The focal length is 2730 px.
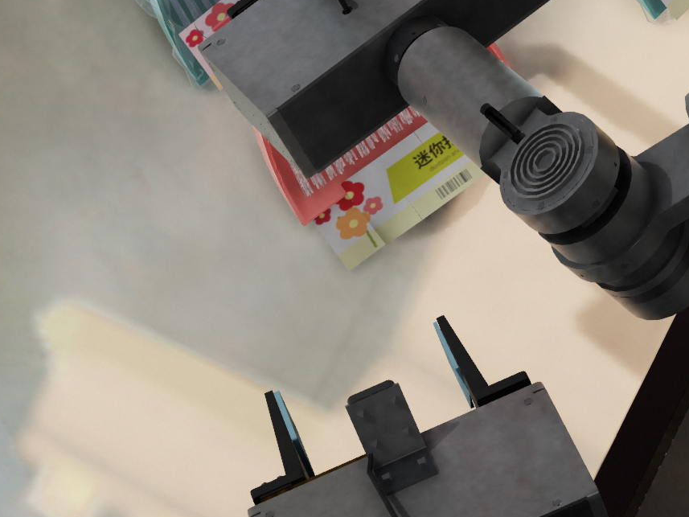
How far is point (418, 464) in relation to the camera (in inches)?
49.84

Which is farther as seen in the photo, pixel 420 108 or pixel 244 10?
pixel 244 10

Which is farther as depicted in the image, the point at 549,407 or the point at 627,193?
the point at 549,407

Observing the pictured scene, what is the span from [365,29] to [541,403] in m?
0.192

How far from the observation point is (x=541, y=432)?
1.259m

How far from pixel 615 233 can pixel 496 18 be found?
162 millimetres

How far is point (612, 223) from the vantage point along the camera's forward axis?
114.7 cm

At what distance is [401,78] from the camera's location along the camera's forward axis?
1.232m

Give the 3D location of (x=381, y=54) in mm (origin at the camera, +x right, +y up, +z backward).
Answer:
(17, 94, -1251)

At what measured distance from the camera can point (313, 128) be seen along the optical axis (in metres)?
1.253

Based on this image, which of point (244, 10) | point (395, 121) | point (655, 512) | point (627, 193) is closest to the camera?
point (627, 193)

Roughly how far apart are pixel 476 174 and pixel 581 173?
31.2cm

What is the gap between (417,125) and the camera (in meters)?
1.446

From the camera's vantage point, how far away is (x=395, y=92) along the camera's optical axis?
4.149ft

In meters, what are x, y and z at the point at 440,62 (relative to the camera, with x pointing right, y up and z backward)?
(0.043, 0.087, -1.210)

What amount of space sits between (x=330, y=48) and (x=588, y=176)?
0.174m

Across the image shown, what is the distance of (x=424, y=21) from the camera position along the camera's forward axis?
4.087 ft
